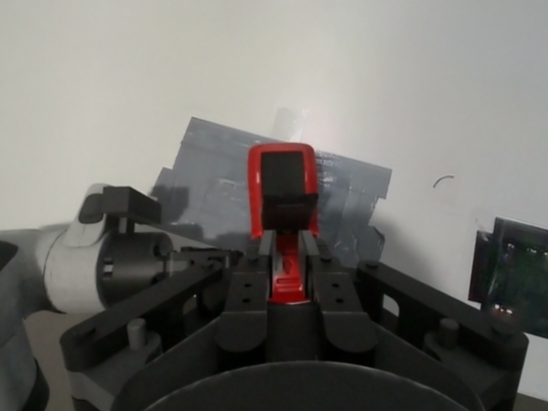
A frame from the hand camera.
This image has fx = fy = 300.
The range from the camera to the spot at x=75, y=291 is 28.4 cm.
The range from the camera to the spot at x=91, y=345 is 8.2 cm.
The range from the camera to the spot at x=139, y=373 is 7.3 cm.
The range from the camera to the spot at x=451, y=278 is 39.9 cm.
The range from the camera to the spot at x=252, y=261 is 12.8 cm.
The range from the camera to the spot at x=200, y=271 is 12.0 cm.
